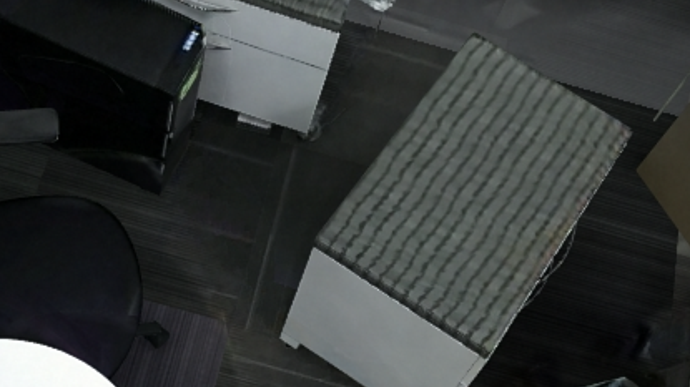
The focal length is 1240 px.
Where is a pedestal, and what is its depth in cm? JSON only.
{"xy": [419, 278], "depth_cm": 280.3}
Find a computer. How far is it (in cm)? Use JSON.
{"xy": [128, 87], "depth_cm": 303.9}
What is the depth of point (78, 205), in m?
2.864
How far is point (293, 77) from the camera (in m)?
3.319
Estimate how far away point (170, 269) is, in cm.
336.3
